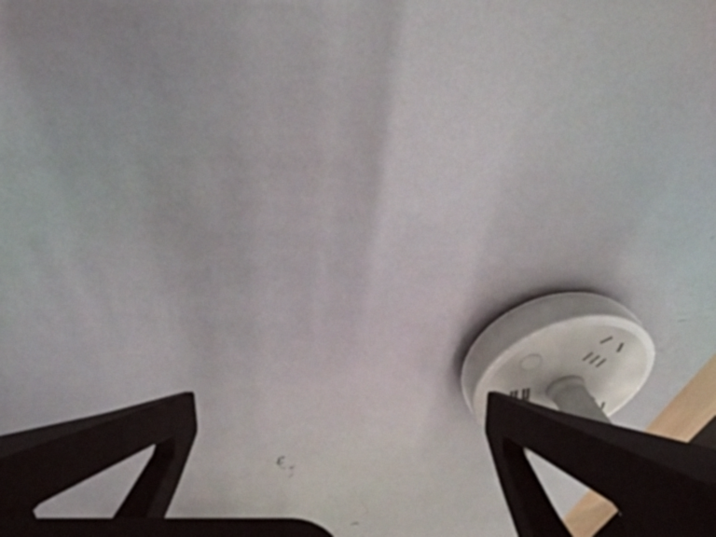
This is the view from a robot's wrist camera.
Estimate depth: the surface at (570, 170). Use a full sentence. The surface at (570, 170) sits 0.207 m from the camera.
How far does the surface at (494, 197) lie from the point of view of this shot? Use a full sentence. The range from the camera to the surface at (494, 197) is 0.210 m.
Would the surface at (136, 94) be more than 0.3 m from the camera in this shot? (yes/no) No.
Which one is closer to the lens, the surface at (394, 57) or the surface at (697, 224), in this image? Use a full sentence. Of the surface at (697, 224) and the surface at (394, 57), the one nearer the lens is the surface at (394, 57).
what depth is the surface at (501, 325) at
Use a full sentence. From the viewpoint of this photo, the surface at (501, 325) is 0.243 m away.
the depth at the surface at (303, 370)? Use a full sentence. Looking through the camera, the surface at (303, 370) is about 0.265 m away.
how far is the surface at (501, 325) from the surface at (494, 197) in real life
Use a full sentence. From the surface at (494, 197) to the surface at (501, 325) it is 0.080 m.
